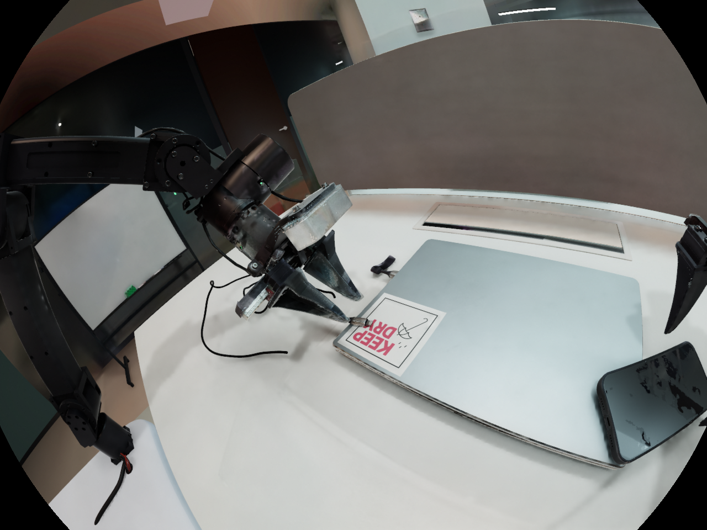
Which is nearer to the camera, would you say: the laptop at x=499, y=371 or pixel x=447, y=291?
laptop at x=499, y=371
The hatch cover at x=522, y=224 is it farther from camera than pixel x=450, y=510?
Yes.
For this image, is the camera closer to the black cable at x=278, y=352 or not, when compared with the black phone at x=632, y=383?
No.
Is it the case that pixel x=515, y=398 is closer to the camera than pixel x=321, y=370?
Yes.
